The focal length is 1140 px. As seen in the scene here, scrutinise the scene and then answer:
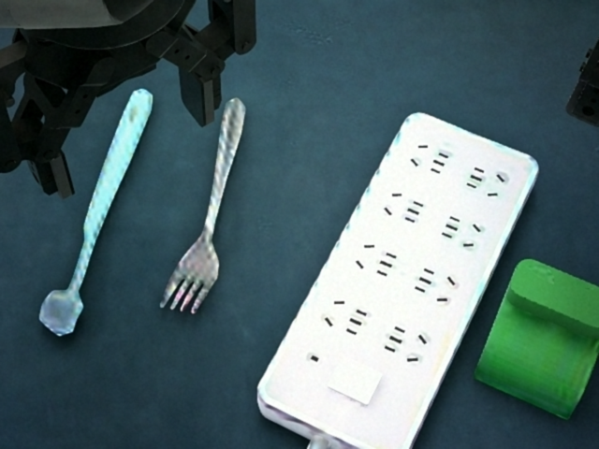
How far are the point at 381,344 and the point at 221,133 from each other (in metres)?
0.20

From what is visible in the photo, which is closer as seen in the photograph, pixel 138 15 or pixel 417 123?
pixel 138 15

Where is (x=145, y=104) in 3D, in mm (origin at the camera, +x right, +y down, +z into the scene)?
(-107, -83, 792)

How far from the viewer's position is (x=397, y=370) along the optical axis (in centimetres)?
66.7

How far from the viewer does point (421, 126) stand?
76.0cm

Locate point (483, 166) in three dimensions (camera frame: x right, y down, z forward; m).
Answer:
(0.120, -0.037, 0.744)

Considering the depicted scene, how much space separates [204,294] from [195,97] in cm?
18.0

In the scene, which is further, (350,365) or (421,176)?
(421,176)

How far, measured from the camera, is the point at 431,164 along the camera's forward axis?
0.74 m

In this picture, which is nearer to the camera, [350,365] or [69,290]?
[350,365]

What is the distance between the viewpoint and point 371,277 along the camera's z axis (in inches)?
27.51

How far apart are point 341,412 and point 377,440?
0.03 m

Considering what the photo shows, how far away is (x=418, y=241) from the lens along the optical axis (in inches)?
28.07

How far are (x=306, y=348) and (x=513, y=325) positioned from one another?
123mm

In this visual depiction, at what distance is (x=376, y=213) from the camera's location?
0.72 m

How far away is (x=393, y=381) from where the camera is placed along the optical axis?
0.66 m

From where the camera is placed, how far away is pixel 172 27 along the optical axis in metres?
0.51
